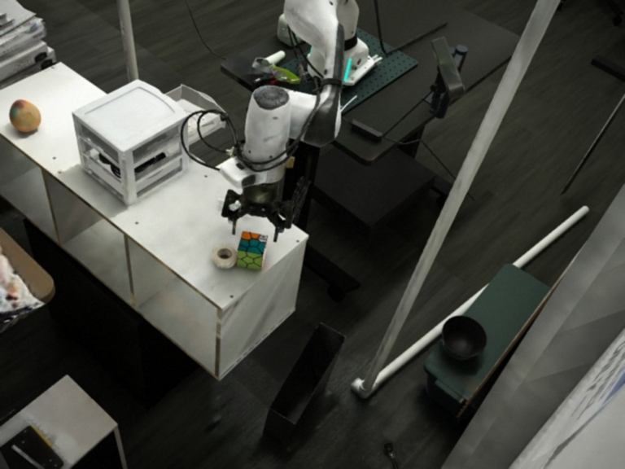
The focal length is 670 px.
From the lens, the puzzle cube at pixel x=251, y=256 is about 1.5 m away.
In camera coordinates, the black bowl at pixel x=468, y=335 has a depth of 2.2 m.
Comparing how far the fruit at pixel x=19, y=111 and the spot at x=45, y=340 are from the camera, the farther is the spot at x=45, y=340.
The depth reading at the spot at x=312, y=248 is 2.5 m.
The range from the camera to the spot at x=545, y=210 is 2.9 m.
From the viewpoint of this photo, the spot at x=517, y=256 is 2.7 m away.
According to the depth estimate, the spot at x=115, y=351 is 2.0 m from the camera.
